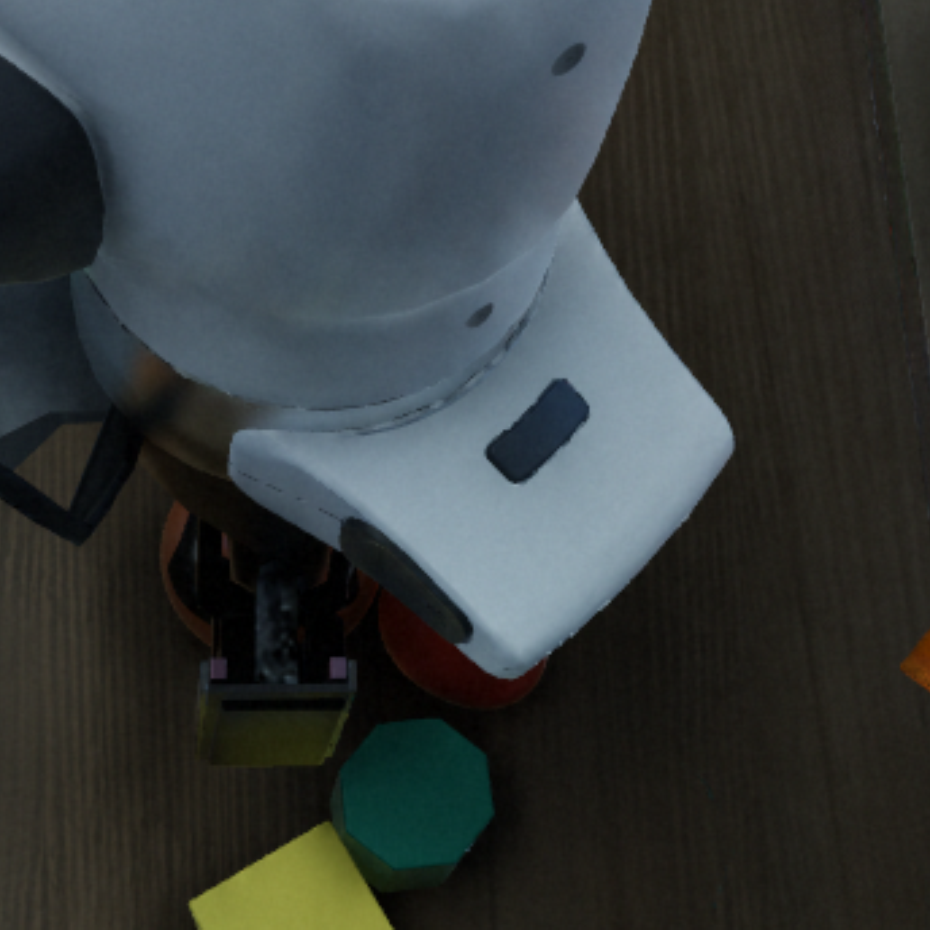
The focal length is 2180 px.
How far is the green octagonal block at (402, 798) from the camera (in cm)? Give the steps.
Physical size ~ 3.8 cm
Edge pixels: (349, 756), (467, 850)
Size in pixels = sqrt((467 - 349)**2 + (850 - 756)**2) = 151 px
Distance = focal length * physical size / size in pixels = 2180 * 3.8 / 151 = 54.9 cm
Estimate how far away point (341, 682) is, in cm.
46.9
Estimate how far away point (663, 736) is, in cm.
60.2
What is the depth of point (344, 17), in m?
0.261
